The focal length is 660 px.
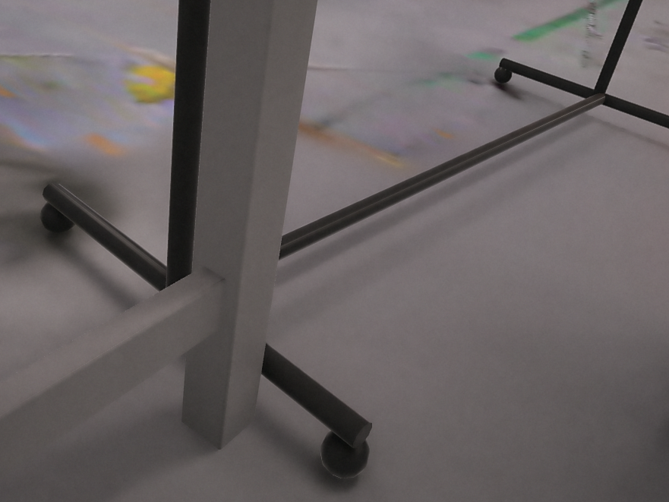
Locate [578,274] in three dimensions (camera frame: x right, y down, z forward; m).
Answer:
(0.279, 0.026, 0.769)

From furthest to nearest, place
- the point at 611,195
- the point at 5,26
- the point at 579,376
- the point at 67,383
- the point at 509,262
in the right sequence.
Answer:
the point at 5,26 → the point at 611,195 → the point at 509,262 → the point at 579,376 → the point at 67,383

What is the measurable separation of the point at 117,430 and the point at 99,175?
38.3cm

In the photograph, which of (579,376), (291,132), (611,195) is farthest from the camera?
(611,195)

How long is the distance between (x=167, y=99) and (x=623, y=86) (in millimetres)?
1028

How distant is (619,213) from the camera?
3.034ft

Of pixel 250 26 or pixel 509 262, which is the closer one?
pixel 250 26

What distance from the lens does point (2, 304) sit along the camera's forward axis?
56.0cm

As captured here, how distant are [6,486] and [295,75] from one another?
321 mm

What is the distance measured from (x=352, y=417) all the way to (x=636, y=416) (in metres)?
0.284

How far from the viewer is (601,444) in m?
0.553

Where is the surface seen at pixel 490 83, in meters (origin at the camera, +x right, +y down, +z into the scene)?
(0.313, -0.339, 1.329)

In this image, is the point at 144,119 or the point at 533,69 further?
the point at 533,69

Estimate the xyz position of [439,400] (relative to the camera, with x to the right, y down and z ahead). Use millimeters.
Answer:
(87, 125, 561)

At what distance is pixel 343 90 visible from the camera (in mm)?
1150

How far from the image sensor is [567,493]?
19.91 inches

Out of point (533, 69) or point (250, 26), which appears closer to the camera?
point (250, 26)

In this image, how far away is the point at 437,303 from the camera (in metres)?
0.674

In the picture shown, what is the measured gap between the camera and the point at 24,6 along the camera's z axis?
1.248m

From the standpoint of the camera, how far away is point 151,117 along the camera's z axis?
925mm

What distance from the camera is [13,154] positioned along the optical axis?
772mm

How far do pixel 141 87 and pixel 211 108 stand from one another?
2.351ft

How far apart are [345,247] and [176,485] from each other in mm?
346
